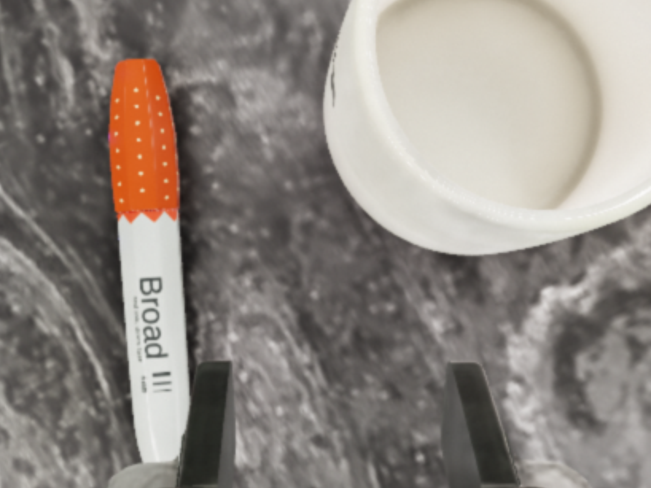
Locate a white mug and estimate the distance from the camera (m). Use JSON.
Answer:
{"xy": [454, 64], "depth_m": 0.289}

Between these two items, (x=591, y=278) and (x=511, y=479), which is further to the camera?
(x=591, y=278)

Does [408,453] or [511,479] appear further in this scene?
[408,453]

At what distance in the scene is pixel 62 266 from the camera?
0.291 meters

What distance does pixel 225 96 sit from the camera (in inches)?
11.53

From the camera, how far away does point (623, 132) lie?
0.852 feet

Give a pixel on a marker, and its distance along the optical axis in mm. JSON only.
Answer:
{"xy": [144, 293], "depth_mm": 277}

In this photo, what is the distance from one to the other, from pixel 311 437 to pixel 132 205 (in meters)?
0.101

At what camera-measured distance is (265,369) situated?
29.2 cm

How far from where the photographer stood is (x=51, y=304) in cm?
29.1

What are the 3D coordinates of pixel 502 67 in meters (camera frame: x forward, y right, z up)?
(0.289, 0.061, 0.061)

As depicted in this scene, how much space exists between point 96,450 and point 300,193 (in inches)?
4.53

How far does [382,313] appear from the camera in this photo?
0.961 feet

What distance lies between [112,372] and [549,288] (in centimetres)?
15.6

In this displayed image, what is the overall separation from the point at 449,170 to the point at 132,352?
0.124 metres

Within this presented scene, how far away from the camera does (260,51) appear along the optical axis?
29.3 centimetres

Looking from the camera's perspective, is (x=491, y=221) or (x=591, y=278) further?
(x=591, y=278)

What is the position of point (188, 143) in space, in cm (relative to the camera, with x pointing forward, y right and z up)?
(29.2, -4.8, 3.5)

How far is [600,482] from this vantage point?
0.963ft
